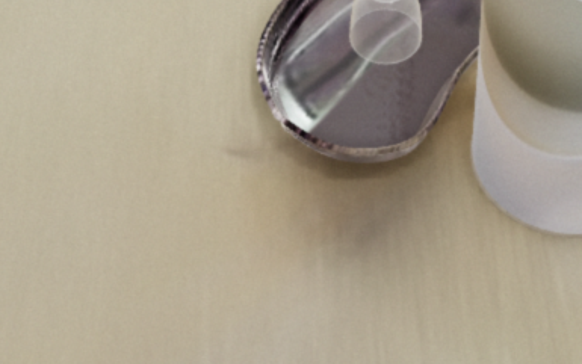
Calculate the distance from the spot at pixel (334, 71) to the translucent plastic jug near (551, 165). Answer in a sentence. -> My estimate is 17.8 cm.
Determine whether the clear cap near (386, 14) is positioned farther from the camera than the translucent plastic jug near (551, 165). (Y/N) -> Y
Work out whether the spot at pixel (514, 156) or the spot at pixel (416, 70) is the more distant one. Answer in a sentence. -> The spot at pixel (416, 70) is further away.
